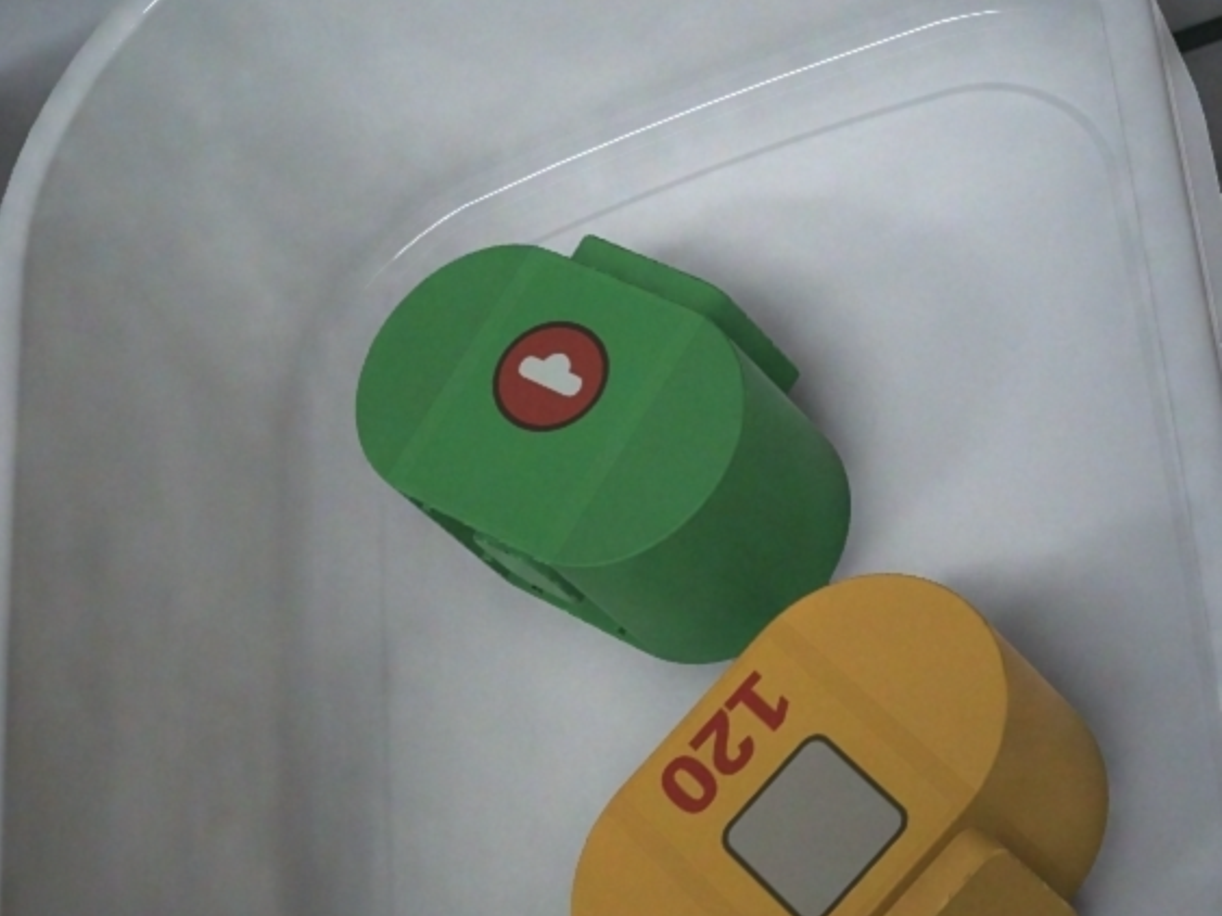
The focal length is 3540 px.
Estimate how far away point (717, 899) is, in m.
0.415
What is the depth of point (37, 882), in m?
0.439
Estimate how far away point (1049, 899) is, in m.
0.415
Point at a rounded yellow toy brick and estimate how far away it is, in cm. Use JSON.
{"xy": [819, 847], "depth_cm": 41.1}
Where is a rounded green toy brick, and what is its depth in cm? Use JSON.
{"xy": [578, 467], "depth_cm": 45.4}
